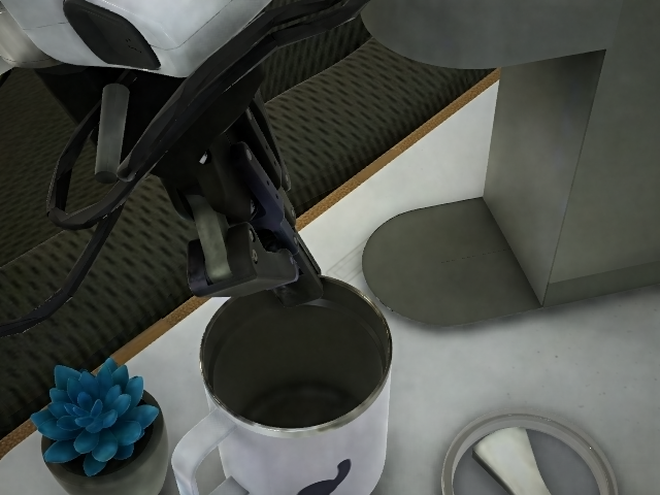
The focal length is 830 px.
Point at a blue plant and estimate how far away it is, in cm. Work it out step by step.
Location: (126, 431)
Edge pixels: (37, 426), (166, 426)
Apparent size = 166 - 37 = 129 px
Physical size ≈ 6.2 cm
Depth = focal length * physical size / apparent size = 830 * 6.2 / 129 = 39.9 cm
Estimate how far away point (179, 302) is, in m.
0.646
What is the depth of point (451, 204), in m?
0.594
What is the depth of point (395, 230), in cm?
57.8
